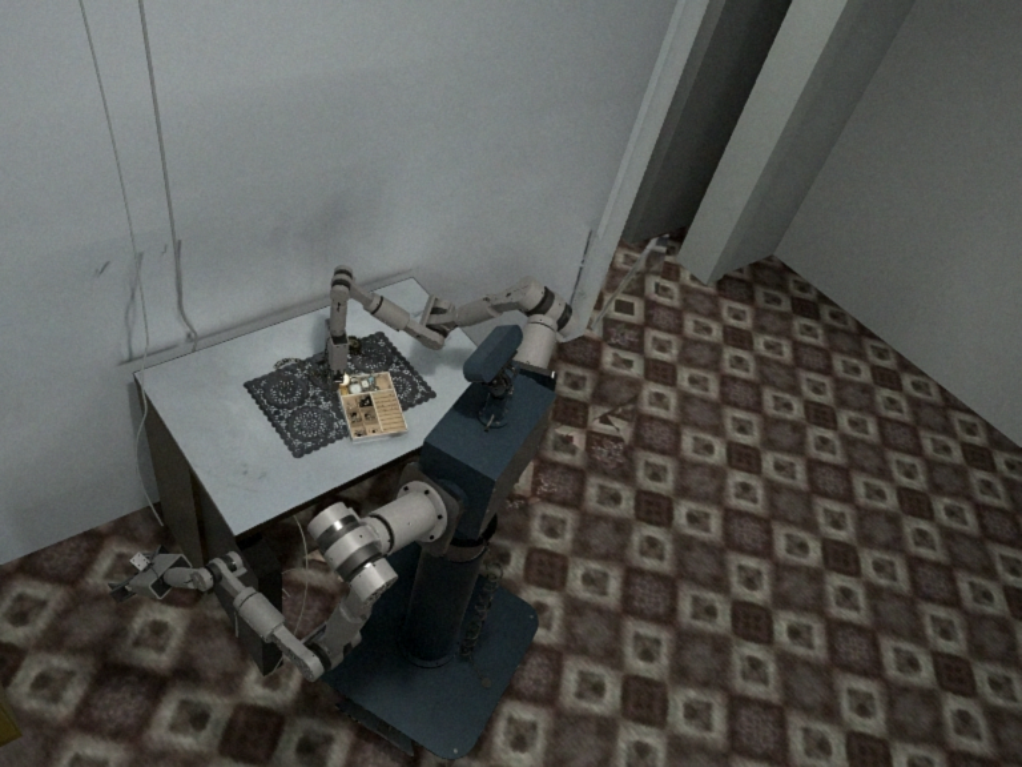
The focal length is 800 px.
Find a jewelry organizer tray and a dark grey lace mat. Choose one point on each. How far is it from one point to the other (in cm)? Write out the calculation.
Jewelry organizer tray: pixel (395, 420), depth ≈ 221.1 cm
Dark grey lace mat: pixel (266, 396), depth ≈ 219.9 cm
Gap across the image ≈ 35.9 cm
Depth gap = 221.1 - 219.9 = 1.2 cm
Total distance = sqrt(gap across the image^2 + depth gap^2) = sqrt(35.9^2 + 1.2^2) = 35.9 cm
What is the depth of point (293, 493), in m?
2.014
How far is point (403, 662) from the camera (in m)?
2.264
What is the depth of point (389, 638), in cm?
230.2
